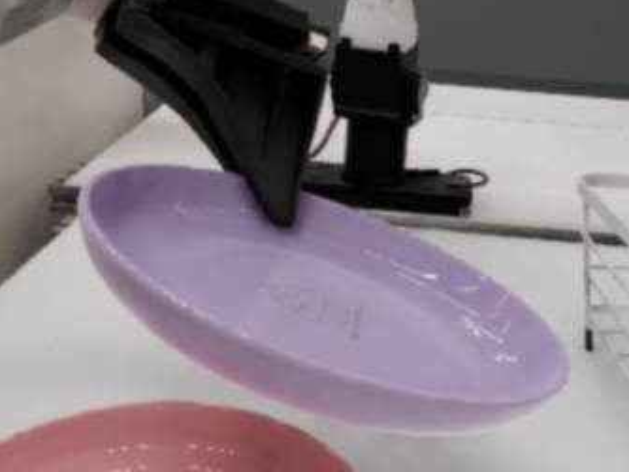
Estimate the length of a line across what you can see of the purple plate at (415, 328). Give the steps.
Real span ≈ 16.8 cm
Opposite edges: (77, 210), (551, 400)
Apparent span = √((551 - 77)² + (400 - 210)²) = 511 px
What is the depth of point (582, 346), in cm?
56.7
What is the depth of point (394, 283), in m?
0.398
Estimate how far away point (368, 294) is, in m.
0.369
